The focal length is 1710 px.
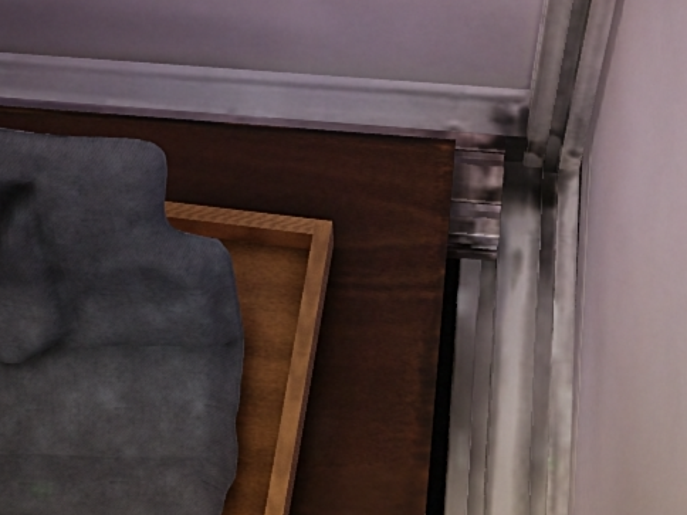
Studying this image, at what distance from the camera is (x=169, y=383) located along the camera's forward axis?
2.535ft

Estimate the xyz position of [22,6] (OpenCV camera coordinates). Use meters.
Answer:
(-0.164, -0.128, 0.870)

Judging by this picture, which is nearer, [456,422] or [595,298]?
[595,298]

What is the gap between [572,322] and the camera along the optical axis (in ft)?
2.832

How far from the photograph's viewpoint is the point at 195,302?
2.470 feet

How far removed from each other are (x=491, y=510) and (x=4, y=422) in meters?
0.234

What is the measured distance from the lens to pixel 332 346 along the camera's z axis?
81.7 cm

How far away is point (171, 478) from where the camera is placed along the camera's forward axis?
29.55 inches

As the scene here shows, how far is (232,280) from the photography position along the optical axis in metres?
0.756

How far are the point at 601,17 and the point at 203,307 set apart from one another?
222 mm

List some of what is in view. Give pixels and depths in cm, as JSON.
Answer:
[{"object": "wooden tray", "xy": [320, 278], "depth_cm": 80.4}]

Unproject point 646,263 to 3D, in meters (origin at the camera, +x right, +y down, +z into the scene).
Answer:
(0.106, 0.002, 0.597)

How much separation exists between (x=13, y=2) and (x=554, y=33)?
0.277m

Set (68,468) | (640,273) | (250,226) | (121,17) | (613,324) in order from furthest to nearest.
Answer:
1. (121,17)
2. (250,226)
3. (68,468)
4. (613,324)
5. (640,273)

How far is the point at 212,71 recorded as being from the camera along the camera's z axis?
903 mm

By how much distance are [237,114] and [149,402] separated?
188 millimetres

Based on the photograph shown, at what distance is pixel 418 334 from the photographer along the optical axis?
32.23 inches

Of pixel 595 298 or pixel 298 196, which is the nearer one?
pixel 595 298
